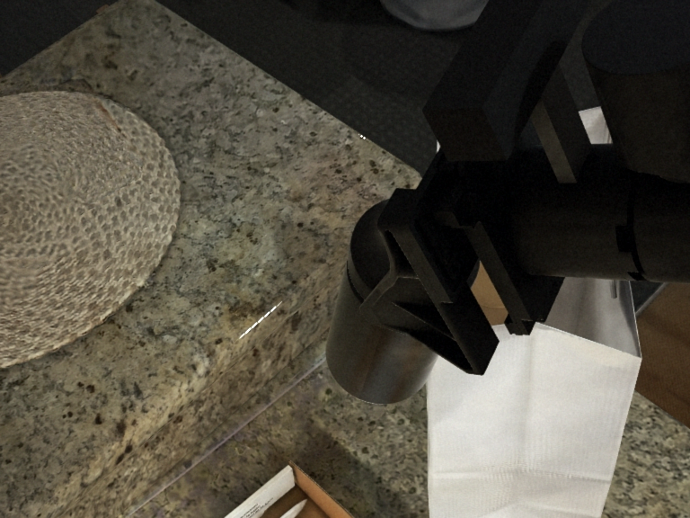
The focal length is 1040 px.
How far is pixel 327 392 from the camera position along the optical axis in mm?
1080

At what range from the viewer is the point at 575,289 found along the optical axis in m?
1.01

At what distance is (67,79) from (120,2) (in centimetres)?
14.1

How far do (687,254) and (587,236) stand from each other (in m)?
0.04

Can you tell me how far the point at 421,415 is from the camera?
1054 mm

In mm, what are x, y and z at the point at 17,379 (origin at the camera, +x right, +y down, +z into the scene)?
(-310, 114, 987)

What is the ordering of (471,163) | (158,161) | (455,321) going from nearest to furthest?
(471,163) → (455,321) → (158,161)

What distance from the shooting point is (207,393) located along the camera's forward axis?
40.03 inches

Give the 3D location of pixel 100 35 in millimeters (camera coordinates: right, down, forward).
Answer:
(-299, -272, 1272)

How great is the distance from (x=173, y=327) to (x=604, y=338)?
0.41m

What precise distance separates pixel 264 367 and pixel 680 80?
30.65 inches

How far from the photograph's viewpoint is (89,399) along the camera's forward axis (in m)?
0.97

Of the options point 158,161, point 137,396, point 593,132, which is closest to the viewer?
point 593,132

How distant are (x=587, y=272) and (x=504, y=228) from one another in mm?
38

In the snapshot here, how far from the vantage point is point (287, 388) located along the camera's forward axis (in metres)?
1.09

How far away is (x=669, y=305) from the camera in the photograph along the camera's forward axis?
2.10 meters

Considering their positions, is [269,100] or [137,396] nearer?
[137,396]

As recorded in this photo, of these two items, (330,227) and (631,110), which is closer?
(631,110)

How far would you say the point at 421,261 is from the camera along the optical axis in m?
0.42

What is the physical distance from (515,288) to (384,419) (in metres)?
0.63

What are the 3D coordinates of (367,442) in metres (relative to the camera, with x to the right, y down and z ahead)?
(0.022, 0.183, 1.043)

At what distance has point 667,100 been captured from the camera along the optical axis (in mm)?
342
